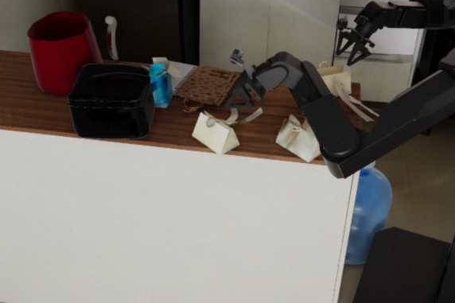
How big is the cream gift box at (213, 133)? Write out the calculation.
Actual size ≈ 13.7 cm
Endpoints: (196, 122), (234, 147)
Size in pixels = √((234 − 196)² + (147 − 122)²) = 45 px
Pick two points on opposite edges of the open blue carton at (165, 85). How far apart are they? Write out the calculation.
Actual size ≈ 14.7 cm
Endpoints: (165, 57), (165, 103)
Size in pixels = 103 − 57 = 46 px
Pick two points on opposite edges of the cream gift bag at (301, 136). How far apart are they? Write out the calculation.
Actual size ≈ 8.4 cm
Endpoints: (292, 152), (307, 128)
Size in pixels = √((307 − 292)² + (152 − 128)²) = 28 px
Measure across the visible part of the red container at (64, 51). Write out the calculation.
Actual size ≈ 21.7 cm
Endpoints: (31, 60), (96, 43)
Size in pixels = √((96 − 31)² + (60 − 43)²) = 67 px
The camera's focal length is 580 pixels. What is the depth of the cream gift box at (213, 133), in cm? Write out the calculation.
Distance = focal length × actual size / size in pixels = 580 × 13.7 / 45 = 176.6 cm
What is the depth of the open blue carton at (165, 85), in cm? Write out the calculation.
Distance = focal length × actual size / size in pixels = 580 × 14.7 / 46 = 185.3 cm
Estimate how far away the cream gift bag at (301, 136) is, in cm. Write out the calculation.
Distance = focal length × actual size / size in pixels = 580 × 8.4 / 28 = 174.0 cm
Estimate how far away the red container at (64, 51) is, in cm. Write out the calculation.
Distance = focal length × actual size / size in pixels = 580 × 21.7 / 67 = 187.9 cm
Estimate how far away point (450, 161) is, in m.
3.058
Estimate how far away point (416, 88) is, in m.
1.312
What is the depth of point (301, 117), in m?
1.813
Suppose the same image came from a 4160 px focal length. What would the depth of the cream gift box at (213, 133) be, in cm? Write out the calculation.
Distance = focal length × actual size / size in pixels = 4160 × 13.7 / 45 = 1266.5 cm
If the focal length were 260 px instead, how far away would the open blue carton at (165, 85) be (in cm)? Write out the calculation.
Distance = focal length × actual size / size in pixels = 260 × 14.7 / 46 = 83.1 cm
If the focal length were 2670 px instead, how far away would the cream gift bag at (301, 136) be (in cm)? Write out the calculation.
Distance = focal length × actual size / size in pixels = 2670 × 8.4 / 28 = 801.0 cm
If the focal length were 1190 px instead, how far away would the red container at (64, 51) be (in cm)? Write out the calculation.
Distance = focal length × actual size / size in pixels = 1190 × 21.7 / 67 = 385.4 cm
